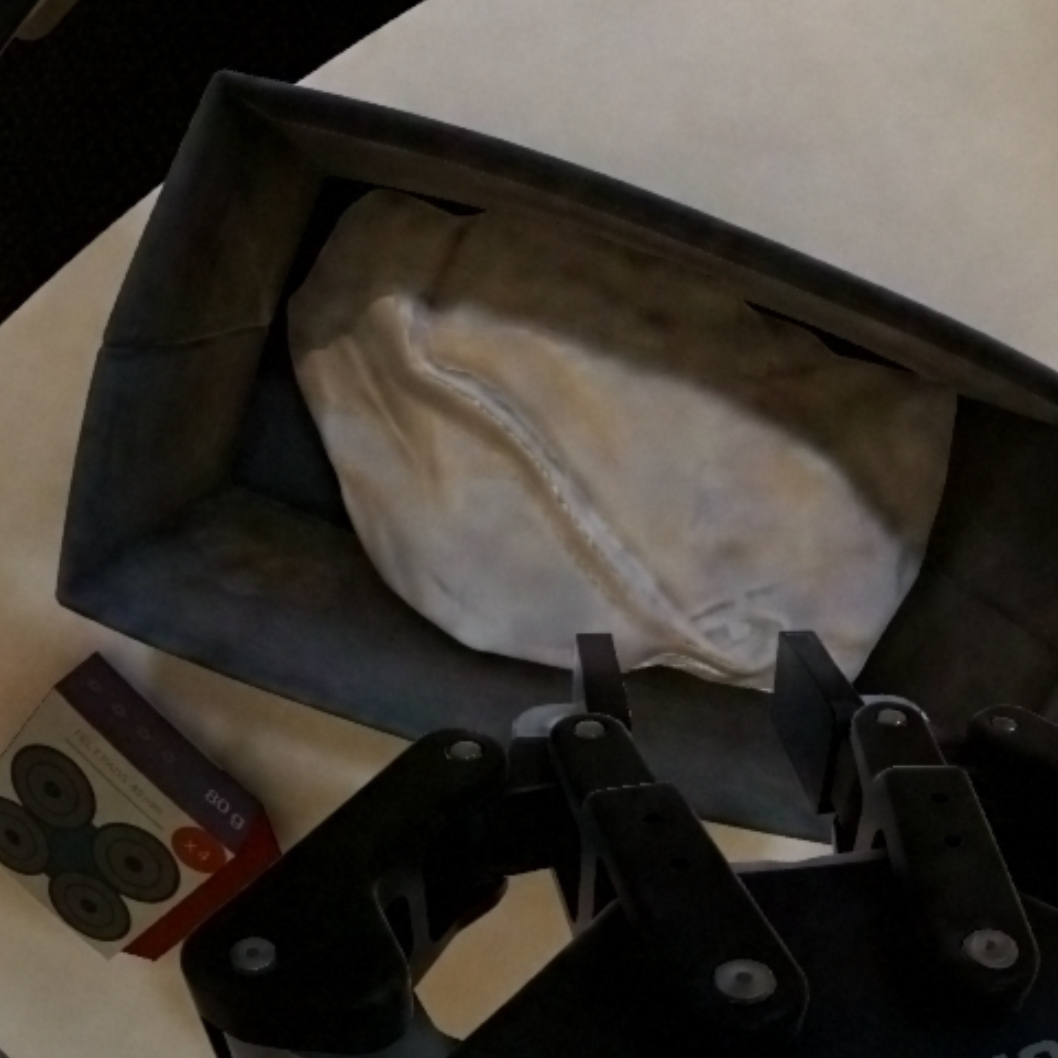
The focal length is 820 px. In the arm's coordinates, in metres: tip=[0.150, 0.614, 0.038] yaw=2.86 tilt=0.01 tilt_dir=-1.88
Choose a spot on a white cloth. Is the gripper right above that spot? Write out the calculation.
White cloth: at (489, 469)
Going straight down, the gripper lands at: (642, 549)
Gap right in the picture ≈ -0.049 m
Gap up in the picture ≈ 0.022 m
Picture right, in the arm's axes = (cos(yaw), sin(yaw)) = (cos(2.86), sin(2.86)) = (-0.961, 0.278)
Picture up, in the arm's axes = (-sin(yaw), cos(yaw)) = (-0.278, -0.961)
Move = gap right * picture right + gap up * picture up = -0.049 * (-0.961, 0.278) + 0.022 * (-0.278, -0.961) = (0.041, -0.035) m
Target = tip + move = (0.150, 0.614) + (0.041, -0.035) = (0.191, 0.579) m
Length of the move = sqrt(0.041^2 + (-0.035)^2) = 0.054 m
Lined up (within 0.02 m)? 0.054 >= 0.02, so no
